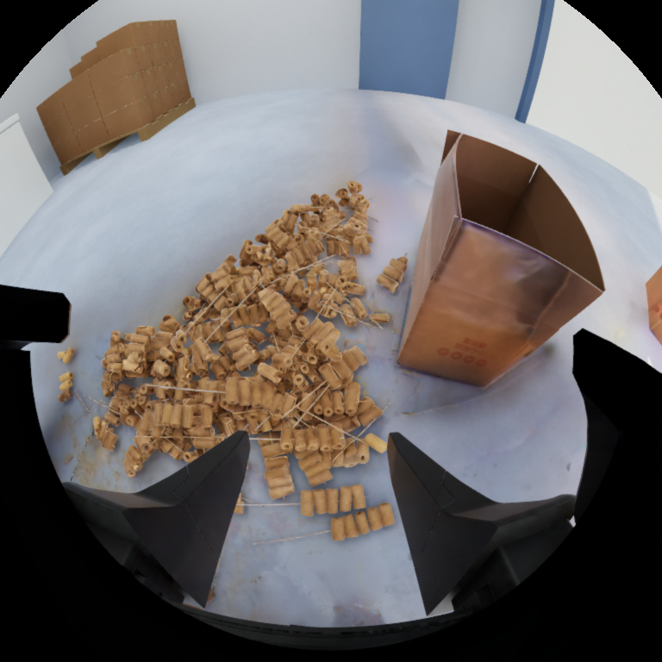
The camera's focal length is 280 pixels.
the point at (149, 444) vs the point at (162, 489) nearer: The point at (162, 489)
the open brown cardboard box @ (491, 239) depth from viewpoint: 9 inches
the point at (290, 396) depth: 17 inches
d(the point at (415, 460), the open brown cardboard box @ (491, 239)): 9 inches
